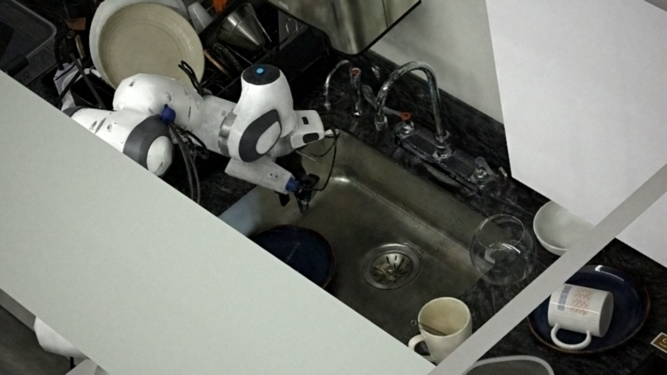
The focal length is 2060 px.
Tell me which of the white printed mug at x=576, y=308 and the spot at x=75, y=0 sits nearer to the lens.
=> The white printed mug at x=576, y=308.
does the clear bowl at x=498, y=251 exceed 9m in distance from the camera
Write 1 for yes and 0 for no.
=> 0
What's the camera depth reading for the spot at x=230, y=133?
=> 3.70m.
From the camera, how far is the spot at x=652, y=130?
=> I'd say 2.95m.
